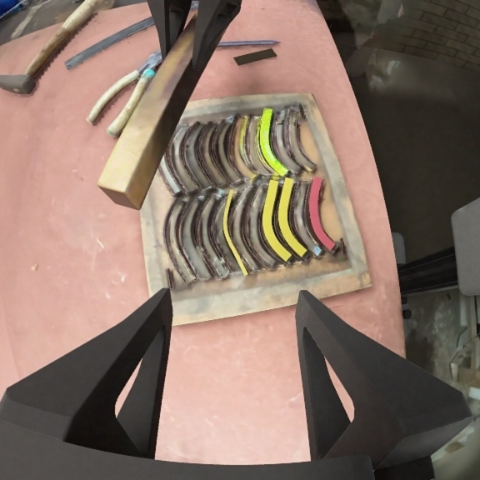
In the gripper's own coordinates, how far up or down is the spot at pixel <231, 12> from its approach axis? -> 14 centimeters up
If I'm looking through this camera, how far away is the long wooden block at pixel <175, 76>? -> About 22 centimeters
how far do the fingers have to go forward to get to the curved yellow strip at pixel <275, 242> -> About 16 centimeters
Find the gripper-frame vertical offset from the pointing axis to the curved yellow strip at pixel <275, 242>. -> 7 centimeters down
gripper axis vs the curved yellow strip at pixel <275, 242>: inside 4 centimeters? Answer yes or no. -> No
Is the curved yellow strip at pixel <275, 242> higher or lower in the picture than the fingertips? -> Higher
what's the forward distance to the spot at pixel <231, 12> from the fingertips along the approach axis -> About 21 centimeters
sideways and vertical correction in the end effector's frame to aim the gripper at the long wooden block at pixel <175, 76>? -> 5 centimeters to the left; 8 centimeters up
